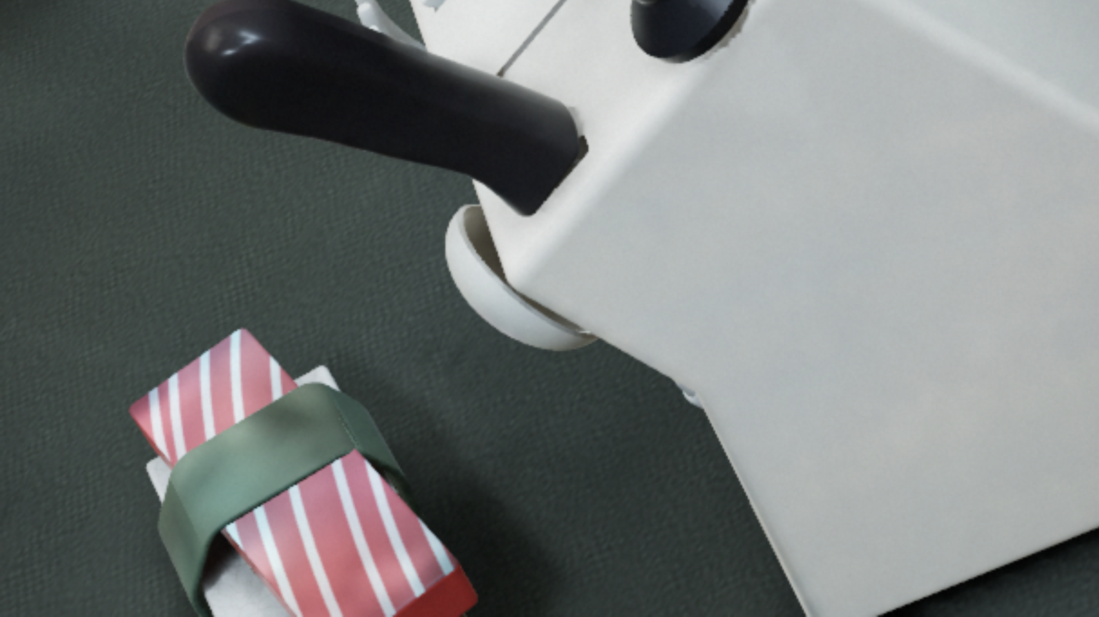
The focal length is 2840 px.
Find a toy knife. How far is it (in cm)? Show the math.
Position in the image: (382, 94)
Edge pixels: (366, 151), (402, 41)
Size in the image = √((402 - 366)² + (151 - 41)²) = 116 px
Actual size ≈ 1.5 cm
Depth = focal length · actual size / size in the image = 2840 · 1.5 / 116 = 36.7 cm
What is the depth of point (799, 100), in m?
0.381
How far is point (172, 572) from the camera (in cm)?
51.2
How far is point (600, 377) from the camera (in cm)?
51.6
